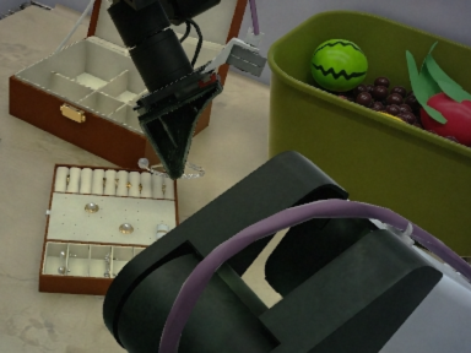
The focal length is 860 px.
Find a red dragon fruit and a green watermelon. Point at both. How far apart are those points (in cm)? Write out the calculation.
Red dragon fruit: at (456, 106), depth ~ 110.3 cm
Green watermelon: at (351, 65), depth ~ 115.4 cm
Difference across the image ~ 13.9 cm
Depth difference = 115.4 - 110.3 = 5.1 cm
Straight-line distance = sqrt(difference across the image**2 + depth difference**2) = sqrt(13.9**2 + 5.1**2) = 14.8 cm
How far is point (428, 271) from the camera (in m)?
0.351
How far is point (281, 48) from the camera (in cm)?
111.0
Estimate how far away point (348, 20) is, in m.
1.213
